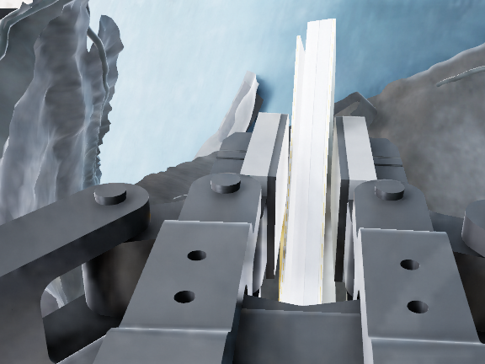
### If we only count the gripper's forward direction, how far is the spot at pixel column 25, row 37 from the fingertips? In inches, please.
0.6 inches

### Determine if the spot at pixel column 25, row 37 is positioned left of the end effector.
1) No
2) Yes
2

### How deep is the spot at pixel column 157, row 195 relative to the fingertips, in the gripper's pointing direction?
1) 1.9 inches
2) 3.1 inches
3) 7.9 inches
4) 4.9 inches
3

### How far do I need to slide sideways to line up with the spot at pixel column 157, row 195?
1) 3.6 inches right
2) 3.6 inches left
2

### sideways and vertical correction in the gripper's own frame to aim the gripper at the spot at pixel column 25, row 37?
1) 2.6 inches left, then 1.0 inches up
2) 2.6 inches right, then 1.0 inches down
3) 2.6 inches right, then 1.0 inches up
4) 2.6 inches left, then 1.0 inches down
1

